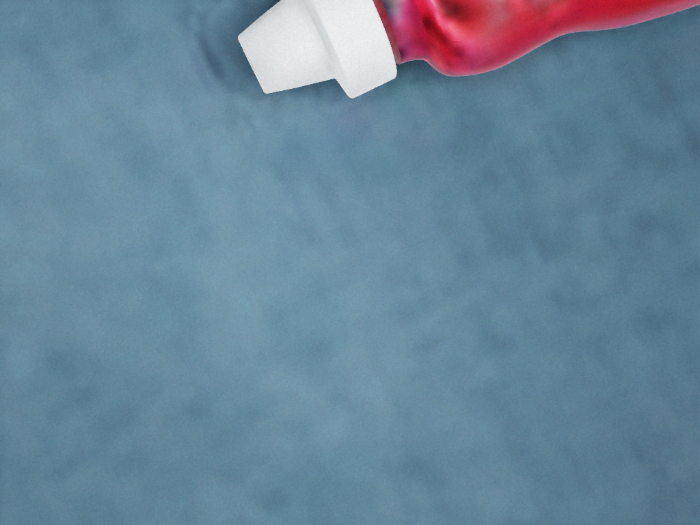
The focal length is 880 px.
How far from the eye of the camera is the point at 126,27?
0.259 metres

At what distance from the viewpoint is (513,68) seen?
10.23 inches

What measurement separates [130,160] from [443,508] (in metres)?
0.137

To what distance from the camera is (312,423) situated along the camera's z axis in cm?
25.8

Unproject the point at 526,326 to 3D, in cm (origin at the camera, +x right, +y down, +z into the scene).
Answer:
(5.2, 1.9, 25.9)

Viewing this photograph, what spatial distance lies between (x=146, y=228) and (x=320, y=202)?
52 mm

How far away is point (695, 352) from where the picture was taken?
259mm

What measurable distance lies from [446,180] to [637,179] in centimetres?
5.6

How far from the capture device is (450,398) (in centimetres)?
25.8

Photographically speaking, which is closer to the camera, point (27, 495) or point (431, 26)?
point (431, 26)

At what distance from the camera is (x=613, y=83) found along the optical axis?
26.0 centimetres

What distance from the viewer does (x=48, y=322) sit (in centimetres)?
25.8

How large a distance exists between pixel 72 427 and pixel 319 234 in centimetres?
9.2

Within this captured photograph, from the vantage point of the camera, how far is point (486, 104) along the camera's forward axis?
0.852ft

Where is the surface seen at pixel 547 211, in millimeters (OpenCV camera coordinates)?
(58, -15, 259)

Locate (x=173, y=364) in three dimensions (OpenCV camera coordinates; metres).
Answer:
(-0.052, 0.030, 0.258)

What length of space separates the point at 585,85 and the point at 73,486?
0.627ft

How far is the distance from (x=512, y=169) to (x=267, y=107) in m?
0.074

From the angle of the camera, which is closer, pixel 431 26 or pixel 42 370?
pixel 431 26

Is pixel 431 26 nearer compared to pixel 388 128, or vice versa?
pixel 431 26

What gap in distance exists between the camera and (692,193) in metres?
0.260
